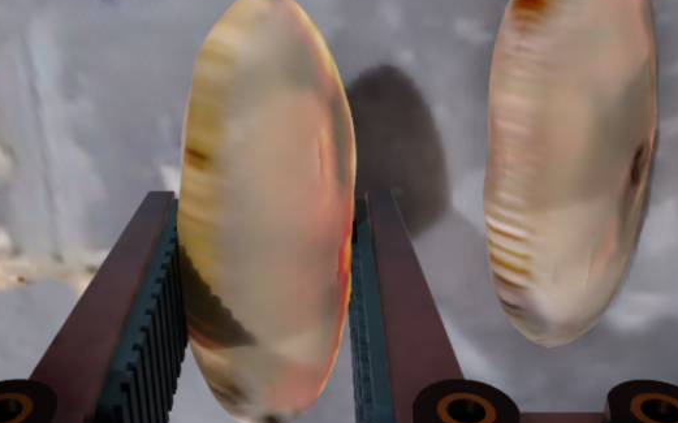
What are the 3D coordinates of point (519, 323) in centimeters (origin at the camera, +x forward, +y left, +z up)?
(18.6, -4.1, -2.5)

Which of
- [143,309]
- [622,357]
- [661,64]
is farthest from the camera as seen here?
[622,357]

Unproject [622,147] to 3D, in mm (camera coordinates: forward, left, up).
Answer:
(159, -54, 12)

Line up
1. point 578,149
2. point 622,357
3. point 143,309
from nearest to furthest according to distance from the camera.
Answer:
point 143,309, point 578,149, point 622,357

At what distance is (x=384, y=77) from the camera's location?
181 millimetres

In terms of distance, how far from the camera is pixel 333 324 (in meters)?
0.140

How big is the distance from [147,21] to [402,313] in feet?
0.315

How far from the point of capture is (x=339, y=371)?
0.704 ft

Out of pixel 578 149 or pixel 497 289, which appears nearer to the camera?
pixel 578 149

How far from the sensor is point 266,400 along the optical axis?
0.469 feet

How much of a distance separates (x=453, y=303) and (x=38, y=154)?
0.346ft

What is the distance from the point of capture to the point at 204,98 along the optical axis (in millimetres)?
123

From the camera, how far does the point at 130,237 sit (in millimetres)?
132

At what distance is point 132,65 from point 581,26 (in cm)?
9.3

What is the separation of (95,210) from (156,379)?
86mm

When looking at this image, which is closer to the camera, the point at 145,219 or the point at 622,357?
the point at 145,219

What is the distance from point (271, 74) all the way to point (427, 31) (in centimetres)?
6.6

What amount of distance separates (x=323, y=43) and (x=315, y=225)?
0.028 m

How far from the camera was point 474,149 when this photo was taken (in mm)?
188

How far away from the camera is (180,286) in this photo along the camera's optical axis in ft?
0.453

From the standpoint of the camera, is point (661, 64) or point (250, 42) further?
point (661, 64)

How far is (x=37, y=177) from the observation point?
19.0cm

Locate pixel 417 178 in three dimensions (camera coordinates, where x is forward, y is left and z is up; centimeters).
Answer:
(19.1, -1.8, 0.8)
